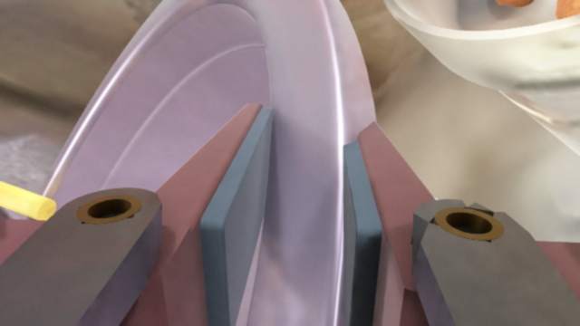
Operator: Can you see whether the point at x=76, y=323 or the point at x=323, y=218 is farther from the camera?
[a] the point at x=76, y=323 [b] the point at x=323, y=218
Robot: [b] the point at x=323, y=218
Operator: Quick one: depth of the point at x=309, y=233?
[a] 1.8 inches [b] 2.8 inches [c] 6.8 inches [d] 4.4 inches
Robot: [b] 2.8 inches
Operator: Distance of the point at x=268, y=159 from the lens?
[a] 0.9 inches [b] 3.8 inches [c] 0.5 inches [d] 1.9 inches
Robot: [b] 3.8 inches
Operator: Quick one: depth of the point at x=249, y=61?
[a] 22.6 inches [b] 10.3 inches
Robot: [b] 10.3 inches
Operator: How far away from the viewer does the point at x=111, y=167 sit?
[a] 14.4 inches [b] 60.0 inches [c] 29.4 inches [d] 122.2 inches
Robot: [a] 14.4 inches
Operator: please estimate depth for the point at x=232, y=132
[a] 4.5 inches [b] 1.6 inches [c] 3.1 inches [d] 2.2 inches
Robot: [c] 3.1 inches
